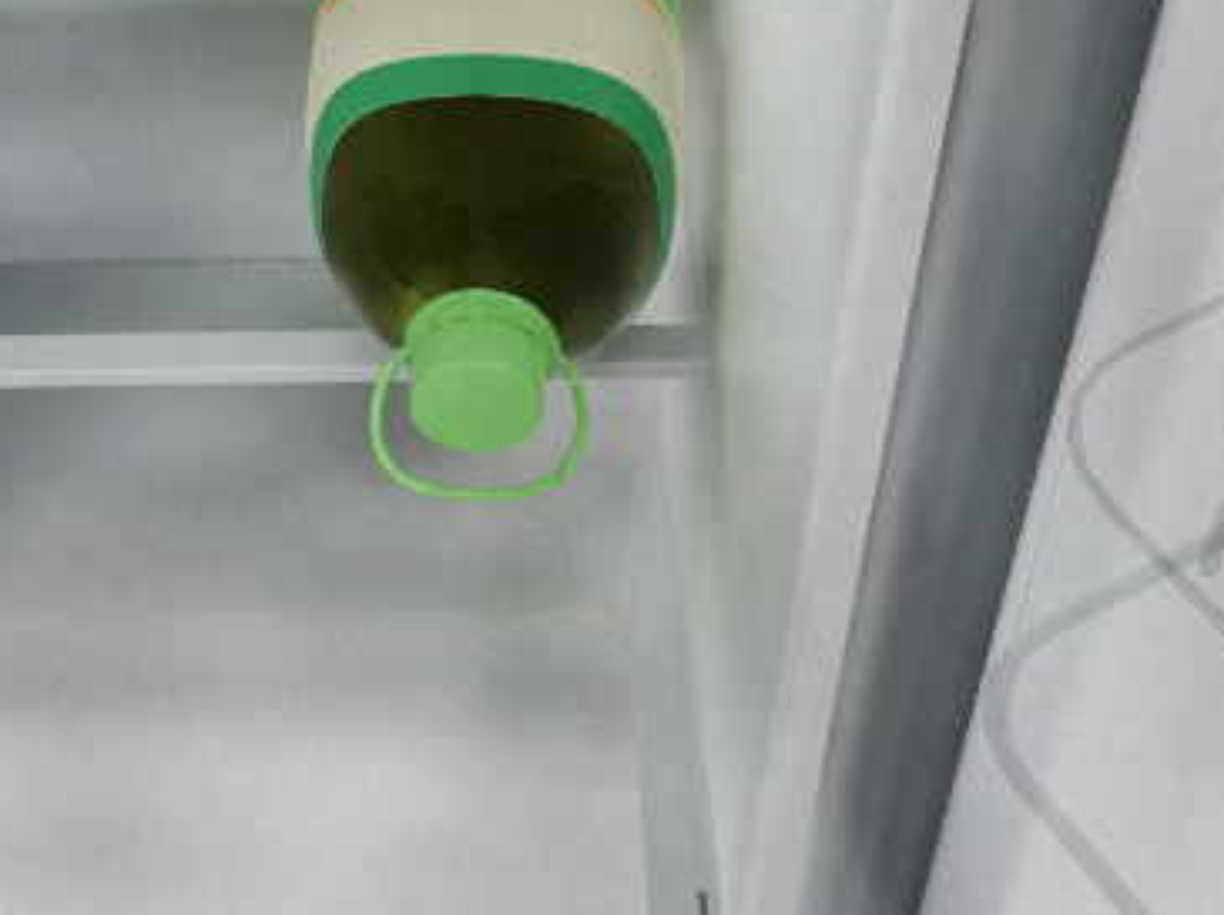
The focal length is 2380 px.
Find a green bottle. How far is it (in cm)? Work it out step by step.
Position in the image: (430, 152)
Edge pixels: (308, 170), (683, 170)
Apparent span = 683 - 308 = 375 px
Actual span ≈ 9.8 cm
Depth = focal length × actual span / apparent span = 2380 × 9.8 / 375 = 62.2 cm
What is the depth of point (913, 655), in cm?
47.1
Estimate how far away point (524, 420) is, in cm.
58.6
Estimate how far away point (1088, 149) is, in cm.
35.8
